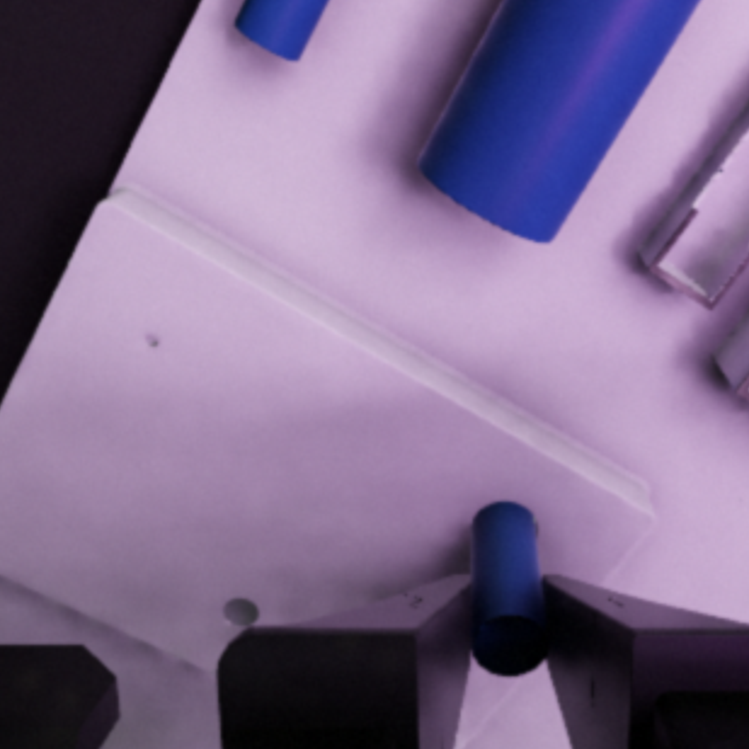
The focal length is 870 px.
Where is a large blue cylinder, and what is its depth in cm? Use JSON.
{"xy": [580, 49], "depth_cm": 15.5}
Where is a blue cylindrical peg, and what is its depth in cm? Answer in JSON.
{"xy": [510, 619], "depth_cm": 17.5}
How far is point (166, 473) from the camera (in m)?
0.21
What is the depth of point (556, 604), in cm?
17.2
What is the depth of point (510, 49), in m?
0.16
